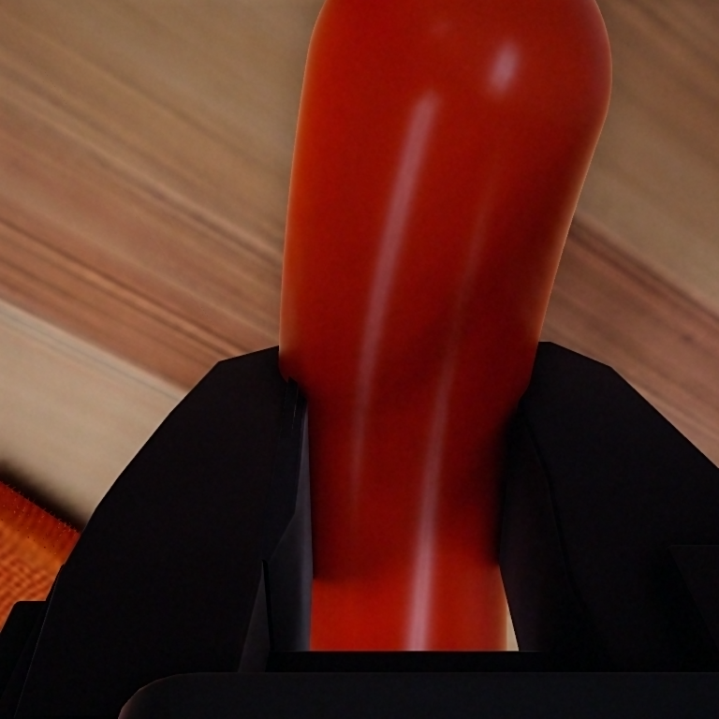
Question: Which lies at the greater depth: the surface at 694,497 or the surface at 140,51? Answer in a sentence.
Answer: Between the surface at 140,51 and the surface at 694,497, the one that lies farther from the camera is the surface at 140,51.

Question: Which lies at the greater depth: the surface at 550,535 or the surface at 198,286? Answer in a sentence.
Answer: Between the surface at 198,286 and the surface at 550,535, the one that lies farther from the camera is the surface at 198,286.

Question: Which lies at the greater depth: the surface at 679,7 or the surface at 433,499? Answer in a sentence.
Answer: Between the surface at 433,499 and the surface at 679,7, the one that lies farther from the camera is the surface at 679,7.

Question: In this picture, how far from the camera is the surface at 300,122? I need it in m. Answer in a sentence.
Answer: The z-distance from the camera to the surface at 300,122 is 0.068m.

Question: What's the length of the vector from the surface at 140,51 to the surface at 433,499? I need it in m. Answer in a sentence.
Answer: A straight line from the surface at 140,51 to the surface at 433,499 would be 0.073m long.

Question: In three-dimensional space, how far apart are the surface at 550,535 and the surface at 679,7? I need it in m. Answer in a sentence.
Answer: A string stretched from the surface at 550,535 to the surface at 679,7 would measure 0.078m.

